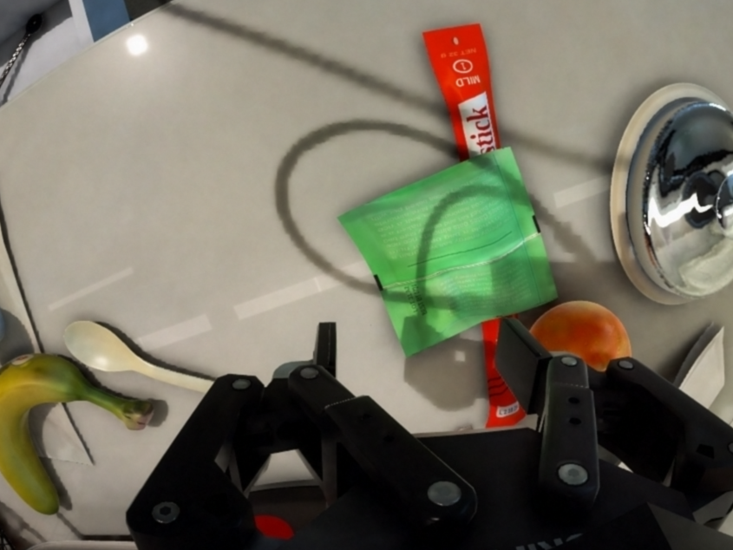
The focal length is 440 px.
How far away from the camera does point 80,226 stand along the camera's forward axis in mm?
225

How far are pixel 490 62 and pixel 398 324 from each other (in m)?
0.159

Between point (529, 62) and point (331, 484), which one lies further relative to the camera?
point (529, 62)

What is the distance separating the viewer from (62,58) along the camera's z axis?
0.332 metres

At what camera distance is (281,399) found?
0.113 m

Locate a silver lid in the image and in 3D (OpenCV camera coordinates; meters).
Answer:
[715, 200], at (0.218, -0.045, 0.209)

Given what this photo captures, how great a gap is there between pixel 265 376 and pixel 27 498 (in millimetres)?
250

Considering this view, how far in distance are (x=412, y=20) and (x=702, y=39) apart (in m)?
0.221

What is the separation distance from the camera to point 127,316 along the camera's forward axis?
9.60 inches

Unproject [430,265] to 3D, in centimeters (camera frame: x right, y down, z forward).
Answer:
(3.4, -0.5, 23.3)

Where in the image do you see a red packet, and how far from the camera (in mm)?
(473, 87), 213 mm

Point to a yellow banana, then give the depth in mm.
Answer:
(25, 376), 221 mm

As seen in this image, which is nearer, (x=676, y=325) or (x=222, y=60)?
(x=222, y=60)

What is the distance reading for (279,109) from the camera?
218mm

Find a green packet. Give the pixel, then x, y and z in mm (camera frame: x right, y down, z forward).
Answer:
[468, 242], at (54, -17, 225)

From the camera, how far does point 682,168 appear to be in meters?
0.208

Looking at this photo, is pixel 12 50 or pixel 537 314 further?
pixel 12 50

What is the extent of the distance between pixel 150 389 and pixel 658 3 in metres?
0.435

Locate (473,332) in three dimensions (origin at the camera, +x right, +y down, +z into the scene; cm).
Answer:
(6.6, 3.6, 26.5)

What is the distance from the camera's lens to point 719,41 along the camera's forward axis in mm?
219

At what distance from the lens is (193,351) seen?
0.833ft
